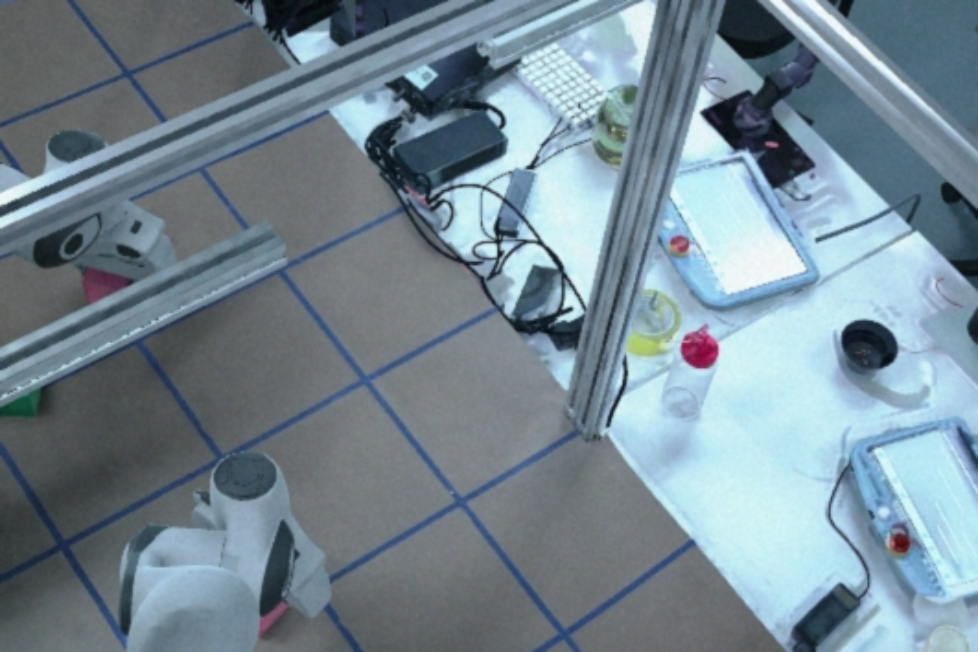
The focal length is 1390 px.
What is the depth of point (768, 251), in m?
2.363
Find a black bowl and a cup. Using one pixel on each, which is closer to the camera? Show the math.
Black bowl: at (881, 336), depth ≈ 231.4 cm
Cup: at (951, 643), depth ≈ 197.9 cm
Depths: 197.9 < 231.4
Closer to the camera: cup
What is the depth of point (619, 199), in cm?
167.0
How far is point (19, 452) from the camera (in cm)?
193.4
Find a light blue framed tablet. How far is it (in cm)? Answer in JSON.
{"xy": [715, 203], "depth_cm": 240.5}
